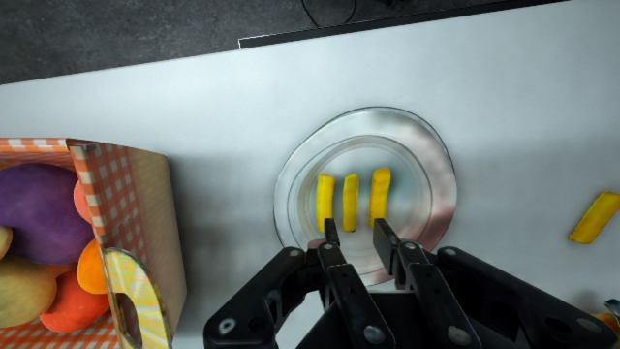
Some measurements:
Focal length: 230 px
* **farthest of the surface at column 9, row 119 and the surface at column 518, row 285:** surface at column 9, row 119
* **camera proximity the yellow toy fry at pixel column 348, row 215 vs the surface at column 113, row 233:** surface at column 113, row 233
* **the surface at column 82, row 75 range from camera (inches):** 7.4
* **the yellow toy fry at pixel column 348, row 215–the surface at column 113, row 233 distance (inches):** 6.4
